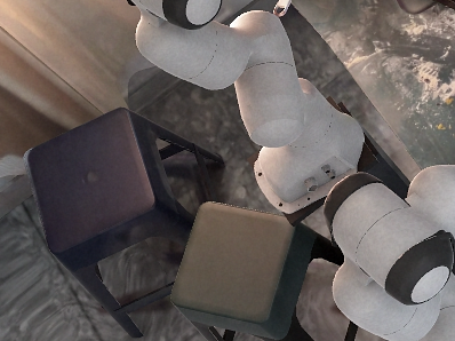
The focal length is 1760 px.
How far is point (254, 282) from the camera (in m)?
3.622
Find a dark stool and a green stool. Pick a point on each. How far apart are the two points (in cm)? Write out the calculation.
Dark stool: at (108, 193), depth ~ 383.0 cm
Green stool: at (244, 251), depth ~ 365.9 cm
Offset in the image plane ~ 32.7 cm
Depth offset = 383.0 - 365.9 = 17.1 cm
Distance = sqrt(offset in the image plane**2 + depth offset**2) = sqrt(32.7**2 + 17.1**2) = 36.9 cm
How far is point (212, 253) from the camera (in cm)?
368.0
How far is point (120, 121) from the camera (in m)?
3.895
